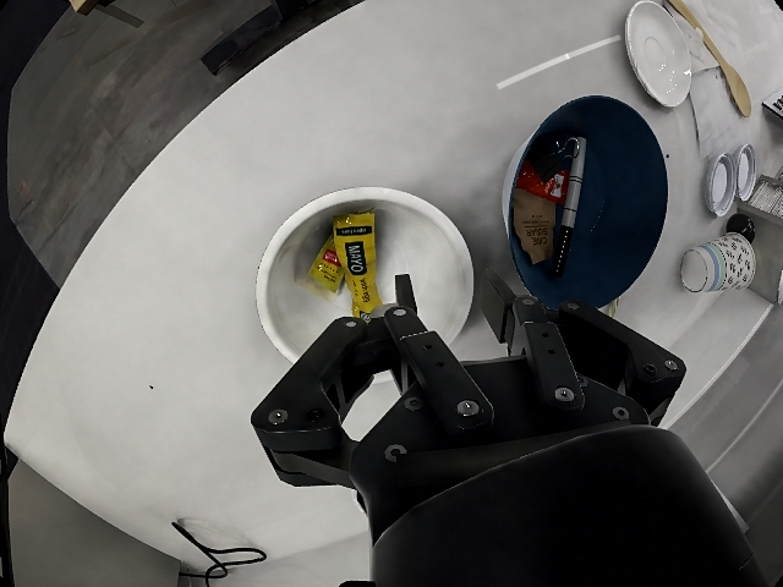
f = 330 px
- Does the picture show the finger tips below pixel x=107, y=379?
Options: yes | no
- no
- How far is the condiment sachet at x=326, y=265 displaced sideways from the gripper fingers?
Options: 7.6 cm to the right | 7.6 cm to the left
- 7.6 cm to the left
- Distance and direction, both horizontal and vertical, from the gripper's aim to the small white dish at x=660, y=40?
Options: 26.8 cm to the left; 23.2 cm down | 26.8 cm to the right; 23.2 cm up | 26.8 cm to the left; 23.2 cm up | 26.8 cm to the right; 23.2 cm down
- 26.8 cm to the right; 23.2 cm up
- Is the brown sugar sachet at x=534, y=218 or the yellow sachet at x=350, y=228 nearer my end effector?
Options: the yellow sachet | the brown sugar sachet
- the yellow sachet
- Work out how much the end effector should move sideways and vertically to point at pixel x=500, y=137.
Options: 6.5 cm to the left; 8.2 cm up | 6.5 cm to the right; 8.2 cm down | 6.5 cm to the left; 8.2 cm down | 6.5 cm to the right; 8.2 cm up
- 6.5 cm to the right; 8.2 cm up
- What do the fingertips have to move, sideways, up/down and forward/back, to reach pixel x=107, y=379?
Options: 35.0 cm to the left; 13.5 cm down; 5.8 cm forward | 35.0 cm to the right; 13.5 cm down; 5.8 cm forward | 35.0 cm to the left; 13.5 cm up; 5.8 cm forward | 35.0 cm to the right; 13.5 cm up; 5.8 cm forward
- 35.0 cm to the left; 13.5 cm down; 5.8 cm forward
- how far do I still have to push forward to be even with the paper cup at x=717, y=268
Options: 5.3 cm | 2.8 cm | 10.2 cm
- 10.2 cm
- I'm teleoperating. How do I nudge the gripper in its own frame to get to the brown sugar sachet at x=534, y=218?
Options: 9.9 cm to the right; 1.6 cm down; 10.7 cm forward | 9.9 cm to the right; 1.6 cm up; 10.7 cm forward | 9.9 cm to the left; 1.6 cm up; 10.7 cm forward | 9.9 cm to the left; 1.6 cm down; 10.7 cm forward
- 9.9 cm to the right; 1.6 cm up; 10.7 cm forward
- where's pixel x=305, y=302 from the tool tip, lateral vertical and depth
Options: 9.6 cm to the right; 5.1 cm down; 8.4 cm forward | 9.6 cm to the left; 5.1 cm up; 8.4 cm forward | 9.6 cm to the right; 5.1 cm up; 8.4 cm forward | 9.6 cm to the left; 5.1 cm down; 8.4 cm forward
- 9.6 cm to the left; 5.1 cm down; 8.4 cm forward
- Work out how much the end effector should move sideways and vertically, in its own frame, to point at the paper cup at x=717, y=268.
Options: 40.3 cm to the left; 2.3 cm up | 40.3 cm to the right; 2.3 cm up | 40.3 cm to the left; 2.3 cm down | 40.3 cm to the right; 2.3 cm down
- 40.3 cm to the right; 2.3 cm down
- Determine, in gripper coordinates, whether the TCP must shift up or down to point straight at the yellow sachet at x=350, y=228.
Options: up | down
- up
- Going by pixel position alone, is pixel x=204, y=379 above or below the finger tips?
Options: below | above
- below
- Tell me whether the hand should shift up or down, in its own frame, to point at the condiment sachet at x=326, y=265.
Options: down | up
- down
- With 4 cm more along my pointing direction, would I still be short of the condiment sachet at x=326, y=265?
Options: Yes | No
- Yes
